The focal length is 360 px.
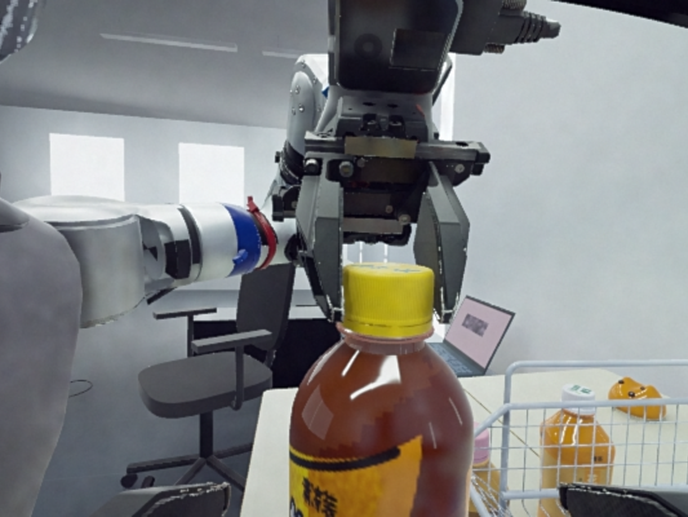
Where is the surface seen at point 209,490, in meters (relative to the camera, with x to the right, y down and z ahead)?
(-0.029, 0.051, 0.082)

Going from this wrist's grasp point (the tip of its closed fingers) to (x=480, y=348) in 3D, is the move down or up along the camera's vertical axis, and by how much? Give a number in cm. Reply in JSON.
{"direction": "down", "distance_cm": 28.4}

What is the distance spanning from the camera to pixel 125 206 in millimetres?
257

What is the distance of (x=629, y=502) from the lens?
0.205 feet

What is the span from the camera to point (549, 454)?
33.7 centimetres

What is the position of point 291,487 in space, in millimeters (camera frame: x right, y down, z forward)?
(-15, 69, 110)

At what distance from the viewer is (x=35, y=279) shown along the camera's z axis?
165 millimetres

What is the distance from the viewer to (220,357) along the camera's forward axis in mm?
1735

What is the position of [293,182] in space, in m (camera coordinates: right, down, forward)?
(-0.041, -0.064, 0.309)

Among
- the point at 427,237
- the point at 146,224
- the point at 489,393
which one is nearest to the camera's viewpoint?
the point at 427,237

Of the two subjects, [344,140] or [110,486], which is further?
[110,486]

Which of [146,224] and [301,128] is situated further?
[146,224]

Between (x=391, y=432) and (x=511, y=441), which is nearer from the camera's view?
(x=391, y=432)

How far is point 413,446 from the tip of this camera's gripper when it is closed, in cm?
1.1

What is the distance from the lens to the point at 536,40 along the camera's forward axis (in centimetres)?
13.7

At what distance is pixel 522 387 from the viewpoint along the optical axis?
742 mm

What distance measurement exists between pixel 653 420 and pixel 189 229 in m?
0.794

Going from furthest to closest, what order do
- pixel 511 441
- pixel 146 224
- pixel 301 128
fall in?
pixel 511 441, pixel 146 224, pixel 301 128

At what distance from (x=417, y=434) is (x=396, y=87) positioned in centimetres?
12.7

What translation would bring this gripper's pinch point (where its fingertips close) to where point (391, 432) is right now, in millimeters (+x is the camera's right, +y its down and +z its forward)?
(0, -13, 2)

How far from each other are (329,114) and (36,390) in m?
0.172

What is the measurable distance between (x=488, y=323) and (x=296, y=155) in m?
1.284

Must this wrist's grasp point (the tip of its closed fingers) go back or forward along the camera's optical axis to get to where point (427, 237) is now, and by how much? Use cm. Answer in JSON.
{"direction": "forward", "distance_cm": 3.4}

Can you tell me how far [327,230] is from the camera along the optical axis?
0.363 feet

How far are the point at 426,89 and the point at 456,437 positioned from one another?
12.8cm

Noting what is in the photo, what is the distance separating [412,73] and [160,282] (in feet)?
0.865

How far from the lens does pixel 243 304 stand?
5.869 feet
